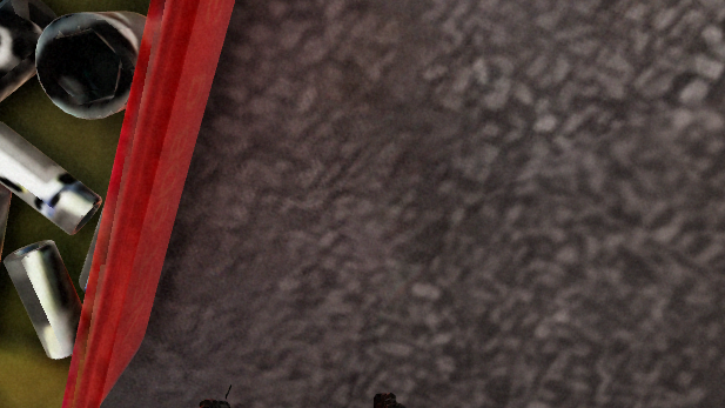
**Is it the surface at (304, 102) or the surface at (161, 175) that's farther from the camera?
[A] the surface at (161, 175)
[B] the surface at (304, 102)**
B

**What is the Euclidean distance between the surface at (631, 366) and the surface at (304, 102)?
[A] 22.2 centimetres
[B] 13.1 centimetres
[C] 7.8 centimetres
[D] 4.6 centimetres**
B

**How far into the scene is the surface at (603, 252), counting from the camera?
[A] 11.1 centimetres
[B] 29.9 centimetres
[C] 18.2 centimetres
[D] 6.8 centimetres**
C

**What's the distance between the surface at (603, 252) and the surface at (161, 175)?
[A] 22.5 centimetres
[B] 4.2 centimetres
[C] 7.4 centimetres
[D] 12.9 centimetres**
D

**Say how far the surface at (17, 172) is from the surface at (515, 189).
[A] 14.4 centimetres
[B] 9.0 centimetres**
A

